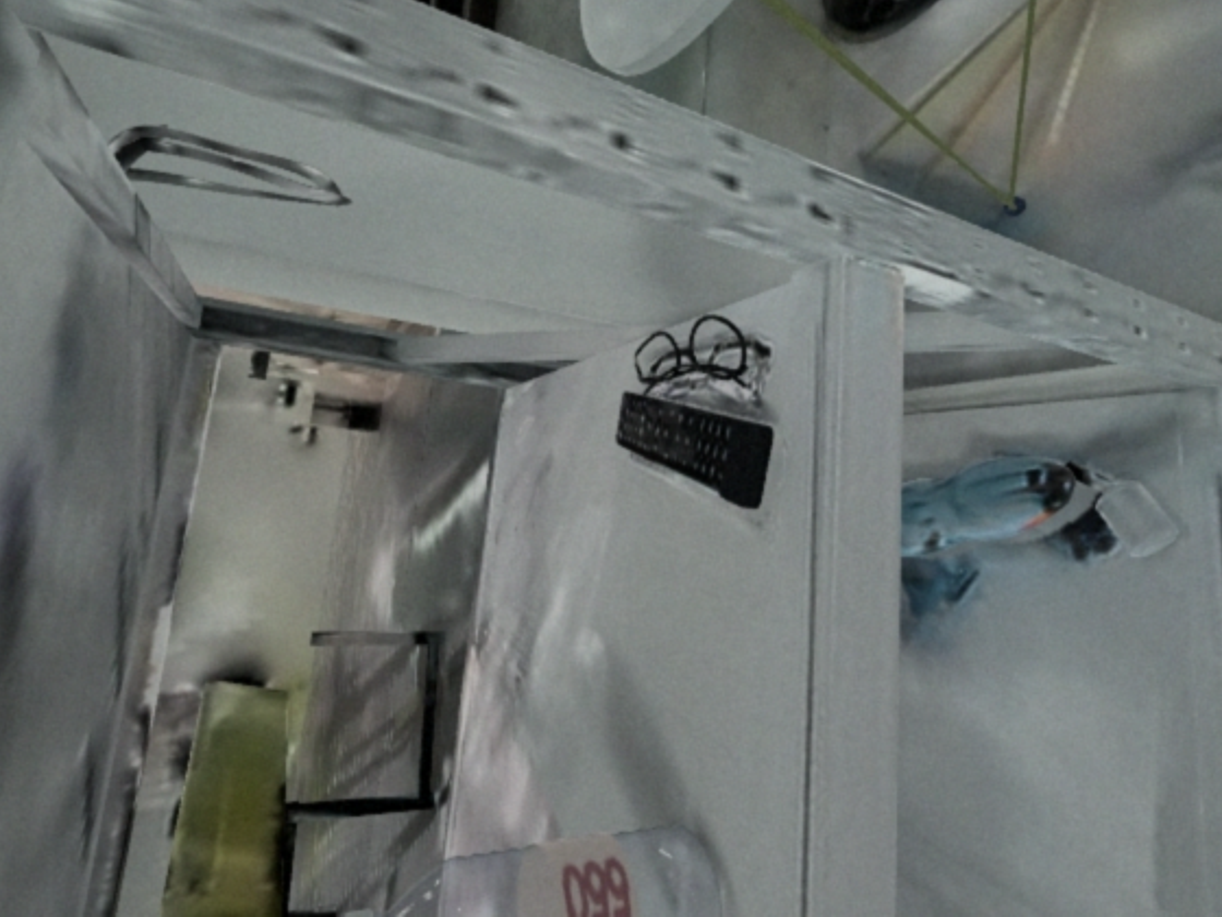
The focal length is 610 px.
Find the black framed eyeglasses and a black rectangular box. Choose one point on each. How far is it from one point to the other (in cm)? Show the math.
Black framed eyeglasses: pixel (647, 380), depth ≈ 46.9 cm
Black rectangular box: pixel (675, 433), depth ≈ 41.6 cm
Offset in the image plane ≈ 3.9 cm
Depth offset = 46.9 − 41.6 = 5.3 cm
Total distance = √(offset in the image plane² + depth offset²) = √(3.9² + 5.3²) = 6.6 cm
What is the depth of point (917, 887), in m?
0.662
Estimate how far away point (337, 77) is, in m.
0.229
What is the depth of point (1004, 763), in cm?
60.3
